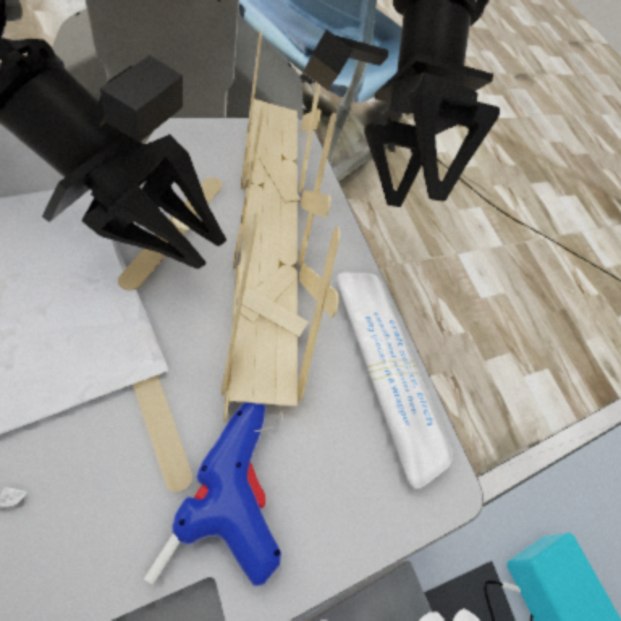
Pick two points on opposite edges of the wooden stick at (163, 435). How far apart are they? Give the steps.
Actual size: about 9.3 cm
Opposite edges: (145, 379), (182, 490)
Size in the image = sqrt((182 - 145)^2 + (490 - 379)^2) = 117 px
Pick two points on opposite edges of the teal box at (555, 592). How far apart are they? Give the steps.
Actual size: about 8.5 cm
Opposite edges: (528, 608), (594, 571)
Size in the image = sqrt((594 - 528)^2 + (608 - 571)^2) = 76 px
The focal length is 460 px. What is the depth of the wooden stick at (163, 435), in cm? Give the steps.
Distance from the camera = focal length * actual size / size in the image = 460 * 9.3 / 117 = 36.6 cm
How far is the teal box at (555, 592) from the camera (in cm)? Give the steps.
Distance from the camera = focal length * actual size / size in the image = 460 * 8.5 / 76 = 51.4 cm
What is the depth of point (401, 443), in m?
0.39
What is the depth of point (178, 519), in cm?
31.0
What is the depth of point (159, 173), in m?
0.35
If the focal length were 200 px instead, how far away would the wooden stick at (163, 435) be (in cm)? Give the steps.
Distance from the camera = focal length * actual size / size in the image = 200 * 9.3 / 117 = 15.9 cm
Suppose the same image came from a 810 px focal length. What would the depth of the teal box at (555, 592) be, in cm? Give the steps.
Distance from the camera = focal length * actual size / size in the image = 810 * 8.5 / 76 = 90.6 cm
